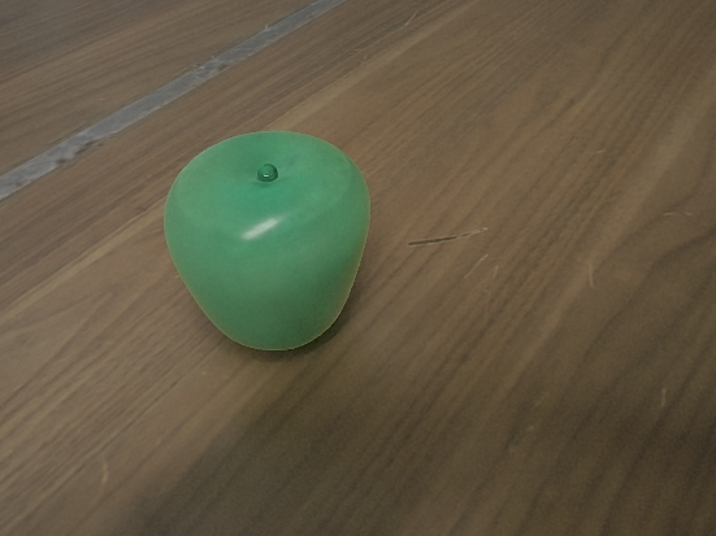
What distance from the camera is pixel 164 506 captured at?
193 millimetres

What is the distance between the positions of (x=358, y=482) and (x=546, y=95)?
0.858 feet

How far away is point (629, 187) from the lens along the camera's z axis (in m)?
0.307

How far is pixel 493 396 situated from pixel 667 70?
272 millimetres

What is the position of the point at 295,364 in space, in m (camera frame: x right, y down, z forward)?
(-0.024, 0.036, 0.231)

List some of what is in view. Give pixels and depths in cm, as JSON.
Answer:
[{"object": "green apple", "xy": [289, 262], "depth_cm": 18.4}]

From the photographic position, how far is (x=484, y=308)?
9.92 inches

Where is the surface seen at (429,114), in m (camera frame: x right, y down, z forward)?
(0.040, -0.086, 0.352)

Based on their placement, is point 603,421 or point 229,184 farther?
point 603,421

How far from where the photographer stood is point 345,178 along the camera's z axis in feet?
0.653

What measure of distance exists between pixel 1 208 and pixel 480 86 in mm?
271

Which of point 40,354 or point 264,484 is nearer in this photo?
point 264,484

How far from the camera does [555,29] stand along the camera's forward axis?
0.427 meters

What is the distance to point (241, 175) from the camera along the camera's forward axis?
196 millimetres

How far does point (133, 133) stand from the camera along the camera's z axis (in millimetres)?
338

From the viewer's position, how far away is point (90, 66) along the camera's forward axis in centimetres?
39.0

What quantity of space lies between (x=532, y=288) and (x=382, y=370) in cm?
7.5

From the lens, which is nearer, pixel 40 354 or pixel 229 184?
pixel 229 184
